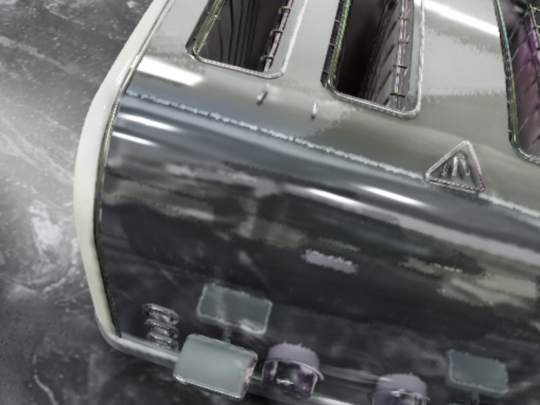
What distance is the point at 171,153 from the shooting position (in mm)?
174

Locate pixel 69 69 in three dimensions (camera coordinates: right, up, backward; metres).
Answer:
(-0.164, 0.113, -0.415)

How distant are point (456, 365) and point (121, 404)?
0.181 m

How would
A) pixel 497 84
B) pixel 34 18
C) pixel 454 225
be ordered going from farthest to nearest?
1. pixel 34 18
2. pixel 497 84
3. pixel 454 225

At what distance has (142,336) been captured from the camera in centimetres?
25.9

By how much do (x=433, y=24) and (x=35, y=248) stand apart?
0.875 feet

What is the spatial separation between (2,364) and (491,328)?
26.0 centimetres

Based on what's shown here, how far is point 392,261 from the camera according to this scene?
17.6 cm

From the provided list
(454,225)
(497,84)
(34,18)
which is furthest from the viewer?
(34,18)

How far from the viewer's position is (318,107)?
0.181 meters

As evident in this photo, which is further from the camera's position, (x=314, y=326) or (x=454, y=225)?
(x=314, y=326)

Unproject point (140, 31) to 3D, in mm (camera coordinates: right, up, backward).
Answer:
(-47, 65, -191)

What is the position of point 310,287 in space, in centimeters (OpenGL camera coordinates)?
(1.4, -3.0, -18.7)

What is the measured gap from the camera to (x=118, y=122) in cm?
17.4

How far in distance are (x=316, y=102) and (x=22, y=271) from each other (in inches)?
9.04

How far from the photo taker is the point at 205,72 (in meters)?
0.183

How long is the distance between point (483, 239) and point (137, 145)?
12.0 cm

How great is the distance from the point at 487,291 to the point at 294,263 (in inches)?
2.70

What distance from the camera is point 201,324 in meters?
0.229

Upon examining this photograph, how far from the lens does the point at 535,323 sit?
17.8 centimetres

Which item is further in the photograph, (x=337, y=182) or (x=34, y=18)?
(x=34, y=18)

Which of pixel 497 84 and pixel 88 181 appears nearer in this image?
pixel 88 181

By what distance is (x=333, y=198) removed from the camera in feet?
0.566
